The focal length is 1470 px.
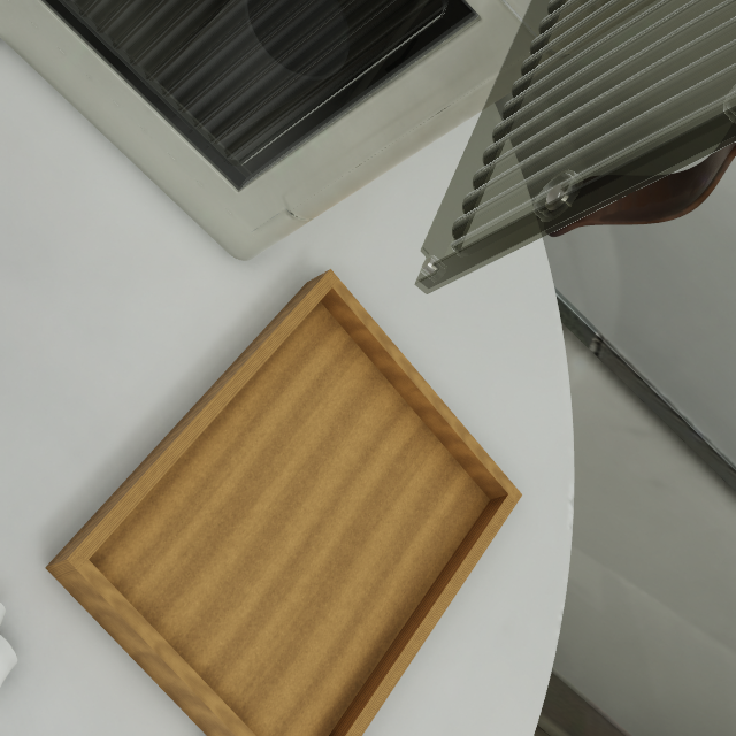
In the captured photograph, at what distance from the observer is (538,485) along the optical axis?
3.052 ft

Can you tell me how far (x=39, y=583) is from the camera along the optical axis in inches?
28.23

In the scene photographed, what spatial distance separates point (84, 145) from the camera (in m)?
0.801

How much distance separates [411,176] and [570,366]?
0.424 metres

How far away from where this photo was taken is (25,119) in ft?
2.570

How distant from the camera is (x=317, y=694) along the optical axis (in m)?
0.784

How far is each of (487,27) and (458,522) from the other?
13.15 inches

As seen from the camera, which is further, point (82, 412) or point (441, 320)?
point (441, 320)

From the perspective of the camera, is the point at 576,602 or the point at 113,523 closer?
the point at 113,523

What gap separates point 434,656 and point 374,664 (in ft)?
0.163

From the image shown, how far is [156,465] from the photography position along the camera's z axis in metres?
0.744

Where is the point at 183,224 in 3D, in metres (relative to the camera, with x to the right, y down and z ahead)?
(-0.103, -0.080, 0.825)

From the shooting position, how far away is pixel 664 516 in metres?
1.425

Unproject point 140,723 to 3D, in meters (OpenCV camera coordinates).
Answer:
(-0.112, 0.176, 0.728)

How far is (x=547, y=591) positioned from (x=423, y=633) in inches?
4.95

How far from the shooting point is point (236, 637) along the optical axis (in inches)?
30.07

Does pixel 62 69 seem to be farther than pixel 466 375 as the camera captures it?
No
